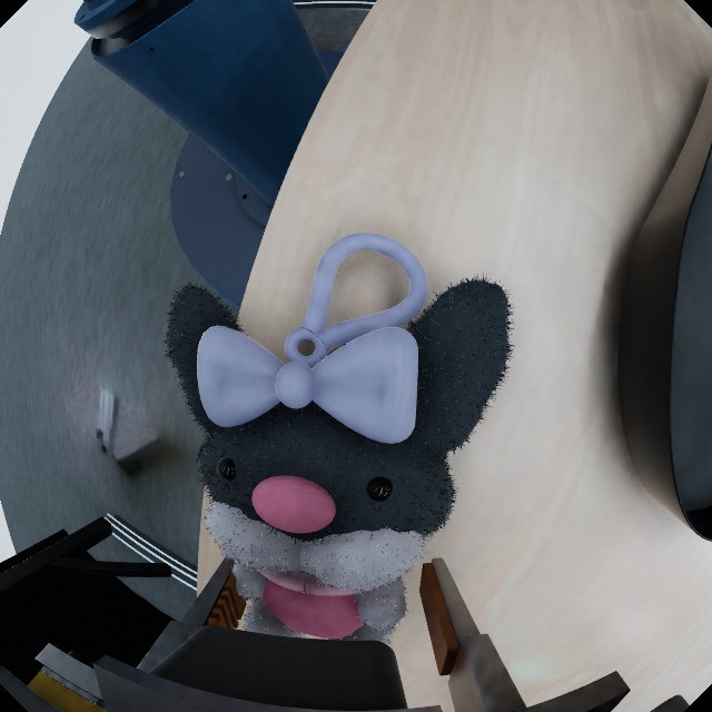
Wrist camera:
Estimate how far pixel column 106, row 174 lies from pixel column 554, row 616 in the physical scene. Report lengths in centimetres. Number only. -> 152.3
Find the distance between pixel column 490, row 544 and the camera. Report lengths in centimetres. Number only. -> 11.0
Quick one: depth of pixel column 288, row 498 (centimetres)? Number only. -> 6.5
